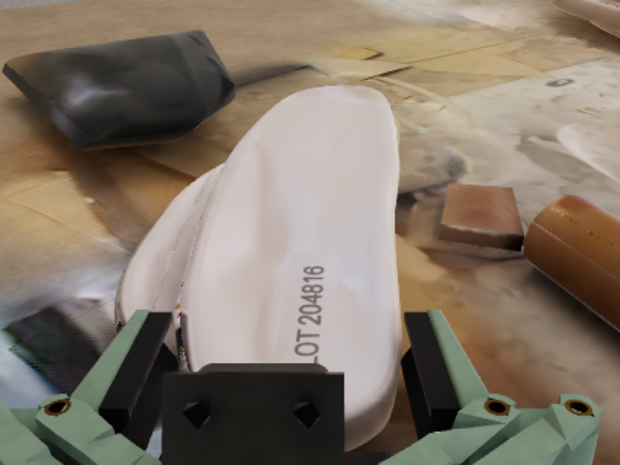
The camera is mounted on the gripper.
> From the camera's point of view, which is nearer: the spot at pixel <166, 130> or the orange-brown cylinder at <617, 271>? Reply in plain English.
That's the orange-brown cylinder at <617, 271>.
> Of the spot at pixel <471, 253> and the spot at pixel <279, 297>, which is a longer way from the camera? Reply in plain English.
The spot at pixel <471, 253>.
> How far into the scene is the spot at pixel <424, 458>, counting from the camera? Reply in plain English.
It's roughly 12.5 centimetres from the lens.
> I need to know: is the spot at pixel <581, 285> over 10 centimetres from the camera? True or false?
True
